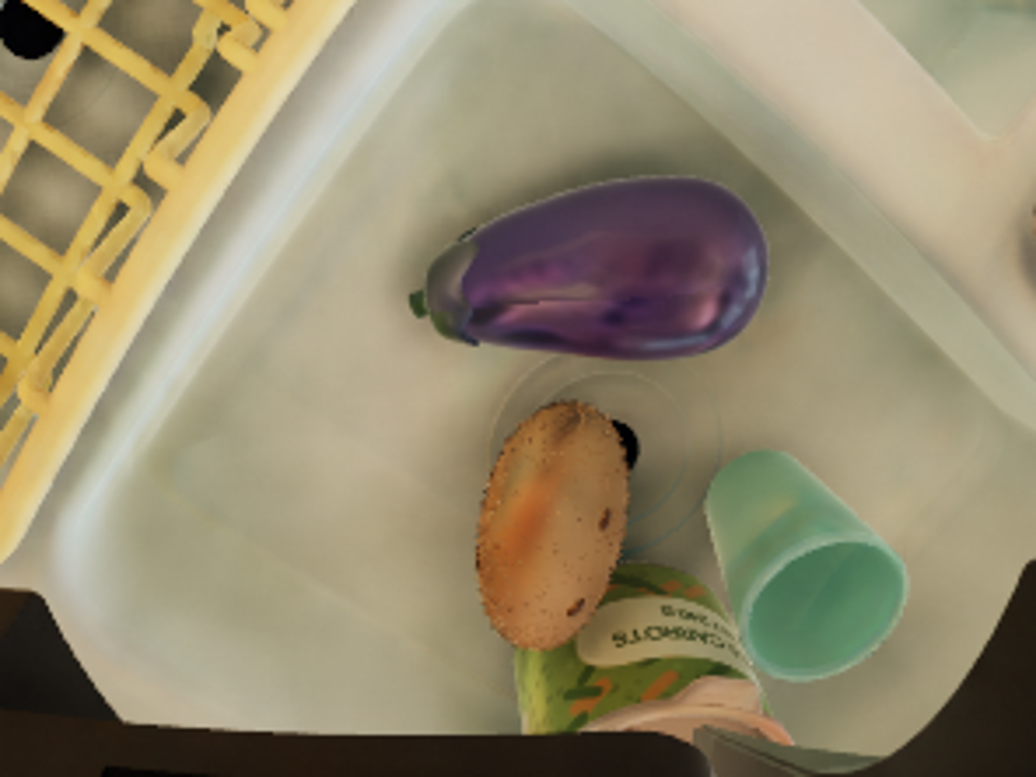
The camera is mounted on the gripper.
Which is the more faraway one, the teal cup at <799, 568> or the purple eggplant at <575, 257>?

the teal cup

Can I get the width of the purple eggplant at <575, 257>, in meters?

0.035 m

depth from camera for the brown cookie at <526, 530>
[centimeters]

19.5 cm

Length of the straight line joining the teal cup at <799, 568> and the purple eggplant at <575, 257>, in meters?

0.111 m

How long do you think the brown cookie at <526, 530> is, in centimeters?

5.8 cm

